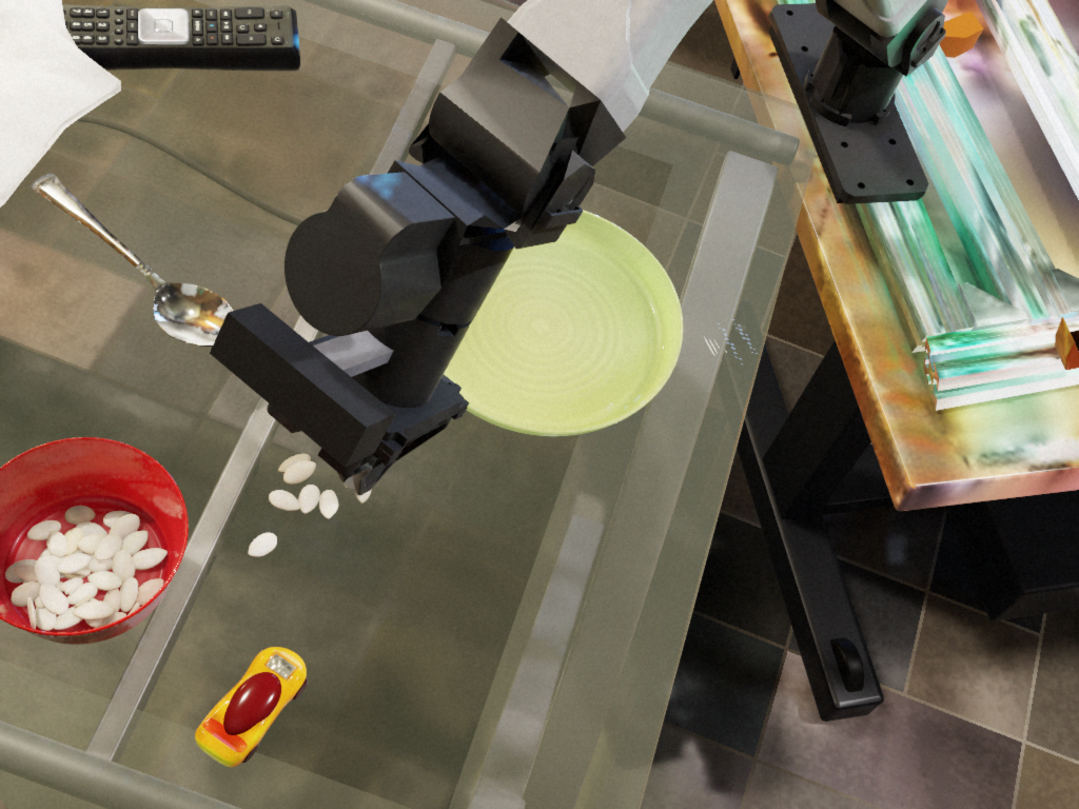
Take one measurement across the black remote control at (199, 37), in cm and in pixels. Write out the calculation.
Actual size ≈ 15.6 cm
Edges: (71, 37), (298, 38)
Apparent size = √((298 − 71)² + (38 − 37)²) = 227 px
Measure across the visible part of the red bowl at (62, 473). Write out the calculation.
Actual size ≈ 11.8 cm
Edges: (94, 437), (94, 642)
Apparent size = 642 − 437 = 205 px
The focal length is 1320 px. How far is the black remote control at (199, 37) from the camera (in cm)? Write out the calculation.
Depth = focal length × actual size ÷ apparent size = 1320 × 15.6 ÷ 227 = 90.7 cm
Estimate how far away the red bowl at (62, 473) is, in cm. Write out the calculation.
Depth = focal length × actual size ÷ apparent size = 1320 × 11.8 ÷ 205 = 76.0 cm
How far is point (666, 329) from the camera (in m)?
0.892
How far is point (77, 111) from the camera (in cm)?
88.6
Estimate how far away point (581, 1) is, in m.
0.610
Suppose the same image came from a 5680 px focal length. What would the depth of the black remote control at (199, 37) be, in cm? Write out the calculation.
Depth = focal length × actual size ÷ apparent size = 5680 × 15.6 ÷ 227 = 390.3 cm
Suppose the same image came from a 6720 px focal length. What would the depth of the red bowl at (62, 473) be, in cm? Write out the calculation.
Depth = focal length × actual size ÷ apparent size = 6720 × 11.8 ÷ 205 = 386.8 cm
